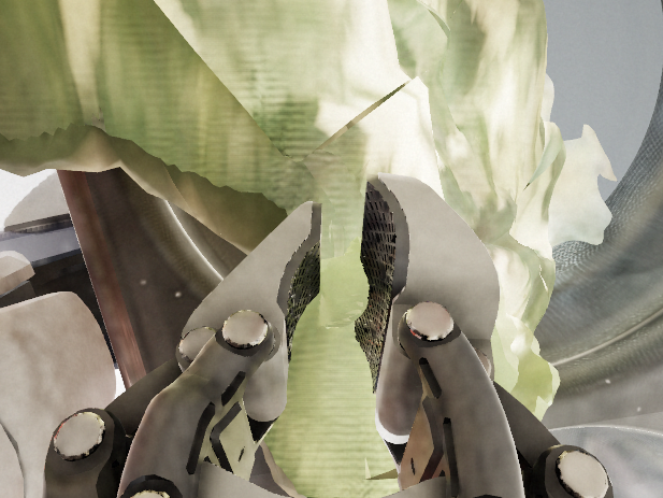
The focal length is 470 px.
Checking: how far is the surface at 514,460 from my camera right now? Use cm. I'd say 6.5 cm.
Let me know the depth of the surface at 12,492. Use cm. The depth is 33.2 cm.
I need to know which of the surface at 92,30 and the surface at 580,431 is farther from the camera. I'd go with the surface at 580,431.
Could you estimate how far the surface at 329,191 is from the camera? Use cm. 17.5 cm from the camera.
